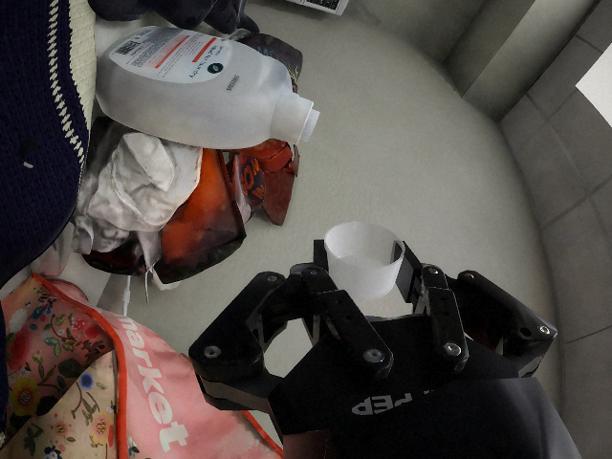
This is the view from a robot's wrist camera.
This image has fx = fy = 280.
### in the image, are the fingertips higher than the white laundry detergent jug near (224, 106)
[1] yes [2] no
[2] no

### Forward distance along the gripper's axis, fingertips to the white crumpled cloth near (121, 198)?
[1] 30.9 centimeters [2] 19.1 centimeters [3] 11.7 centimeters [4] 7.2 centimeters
[3] 11.7 centimeters

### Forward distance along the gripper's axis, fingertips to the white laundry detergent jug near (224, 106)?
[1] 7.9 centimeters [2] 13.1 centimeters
[2] 13.1 centimeters

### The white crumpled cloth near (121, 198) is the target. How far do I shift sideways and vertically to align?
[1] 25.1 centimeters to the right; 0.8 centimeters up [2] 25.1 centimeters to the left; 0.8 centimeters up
[2] 25.1 centimeters to the left; 0.8 centimeters up

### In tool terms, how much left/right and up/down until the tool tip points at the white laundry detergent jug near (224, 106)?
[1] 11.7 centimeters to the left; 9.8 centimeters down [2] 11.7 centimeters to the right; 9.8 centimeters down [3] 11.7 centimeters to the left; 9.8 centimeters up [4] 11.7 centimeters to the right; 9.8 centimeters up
[3] 11.7 centimeters to the left; 9.8 centimeters up

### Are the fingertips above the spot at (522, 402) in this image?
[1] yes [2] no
[1] yes

